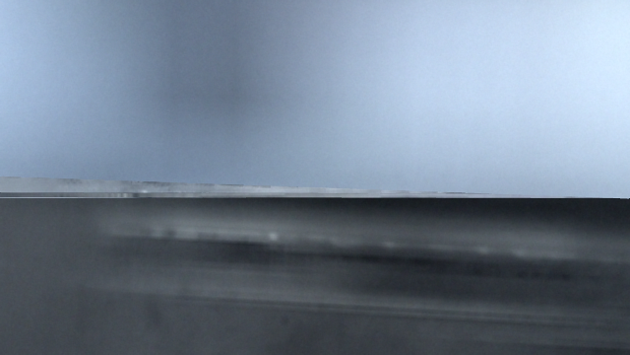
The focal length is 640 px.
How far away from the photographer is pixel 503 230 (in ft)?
1.106

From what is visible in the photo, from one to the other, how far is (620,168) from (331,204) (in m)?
0.182

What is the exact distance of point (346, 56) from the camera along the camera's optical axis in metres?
0.173

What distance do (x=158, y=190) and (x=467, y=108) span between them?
0.089 meters

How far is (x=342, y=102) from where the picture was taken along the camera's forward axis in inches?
6.85

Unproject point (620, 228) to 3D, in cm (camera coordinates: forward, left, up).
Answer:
(33.5, -16.1, -2.7)

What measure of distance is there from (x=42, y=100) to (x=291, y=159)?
71 millimetres

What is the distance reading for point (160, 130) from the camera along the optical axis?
0.176m

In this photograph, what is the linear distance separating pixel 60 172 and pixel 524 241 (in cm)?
24.4

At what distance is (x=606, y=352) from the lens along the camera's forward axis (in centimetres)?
34.1

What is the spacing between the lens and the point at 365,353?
0.344 meters

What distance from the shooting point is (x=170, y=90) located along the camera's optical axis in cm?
17.5

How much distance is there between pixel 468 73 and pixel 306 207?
0.585 ft

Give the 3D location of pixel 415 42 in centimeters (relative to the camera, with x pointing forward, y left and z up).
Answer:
(17.2, -2.7, 3.6)

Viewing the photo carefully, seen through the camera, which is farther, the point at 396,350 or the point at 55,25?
the point at 396,350

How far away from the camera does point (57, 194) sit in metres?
0.179

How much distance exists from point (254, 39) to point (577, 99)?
0.089 m

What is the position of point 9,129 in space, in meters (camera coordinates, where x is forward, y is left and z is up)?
(0.177, 0.085, 0.013)

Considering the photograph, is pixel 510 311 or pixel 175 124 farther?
pixel 510 311

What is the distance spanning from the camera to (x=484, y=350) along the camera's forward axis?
13.48 inches

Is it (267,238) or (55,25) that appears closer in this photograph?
(55,25)
